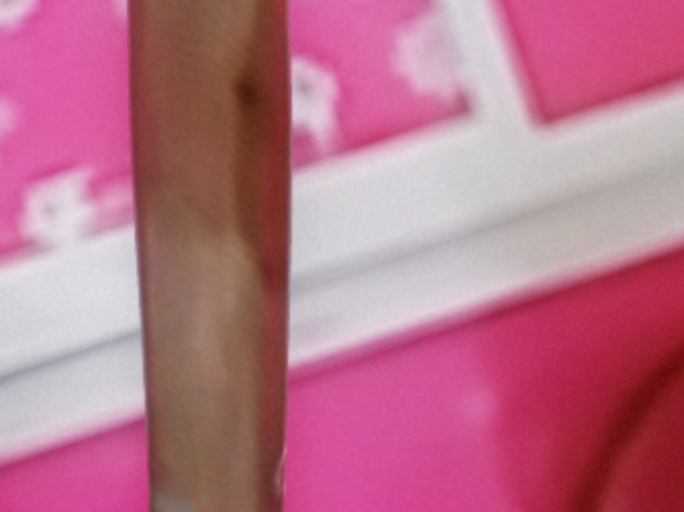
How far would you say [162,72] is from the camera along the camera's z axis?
0.435 feet

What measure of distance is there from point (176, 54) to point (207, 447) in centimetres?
7.2

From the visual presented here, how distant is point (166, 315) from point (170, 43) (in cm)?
4.9

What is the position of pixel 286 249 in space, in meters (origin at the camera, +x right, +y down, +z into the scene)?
(-0.010, -0.001, 0.139)

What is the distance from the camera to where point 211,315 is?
0.418ft

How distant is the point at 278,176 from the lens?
0.450 feet

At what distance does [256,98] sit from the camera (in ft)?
0.442

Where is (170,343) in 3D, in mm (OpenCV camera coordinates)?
(-31, 16, 128)

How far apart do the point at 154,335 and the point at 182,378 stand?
0.40 inches

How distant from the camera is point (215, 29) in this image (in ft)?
0.437

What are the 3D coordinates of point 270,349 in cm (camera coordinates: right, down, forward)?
(-1.3, 1.7, 13.2)

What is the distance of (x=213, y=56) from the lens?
0.435 feet

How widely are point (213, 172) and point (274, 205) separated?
1.3cm

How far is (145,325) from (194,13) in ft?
0.189

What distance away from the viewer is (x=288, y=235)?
0.462 feet

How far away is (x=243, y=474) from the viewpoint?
0.413ft

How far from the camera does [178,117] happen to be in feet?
0.430
